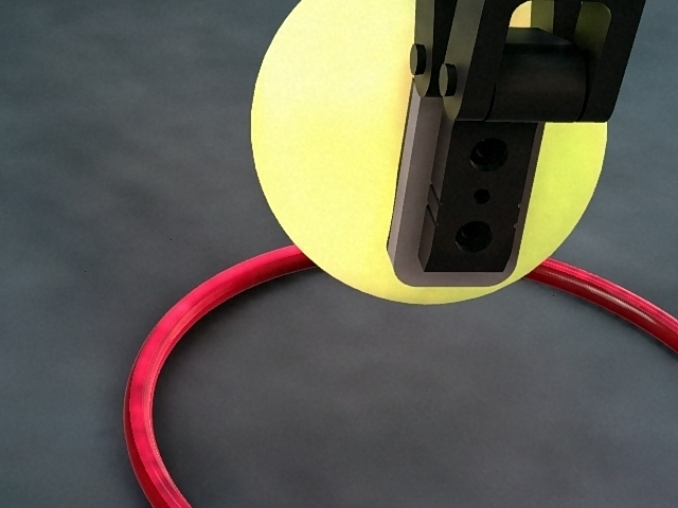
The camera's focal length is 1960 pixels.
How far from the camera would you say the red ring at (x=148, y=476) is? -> 358 millimeters
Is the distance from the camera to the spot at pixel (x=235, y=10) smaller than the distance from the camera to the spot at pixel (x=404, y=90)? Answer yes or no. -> No
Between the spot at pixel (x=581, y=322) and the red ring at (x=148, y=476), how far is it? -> 115 millimeters
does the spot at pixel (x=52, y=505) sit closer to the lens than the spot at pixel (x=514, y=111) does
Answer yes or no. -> No
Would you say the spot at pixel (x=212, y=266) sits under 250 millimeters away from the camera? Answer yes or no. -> No
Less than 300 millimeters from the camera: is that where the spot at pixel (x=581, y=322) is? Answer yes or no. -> No
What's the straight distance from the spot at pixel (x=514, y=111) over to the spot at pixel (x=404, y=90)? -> 42 millimeters
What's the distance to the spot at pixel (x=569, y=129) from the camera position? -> 342 millimeters
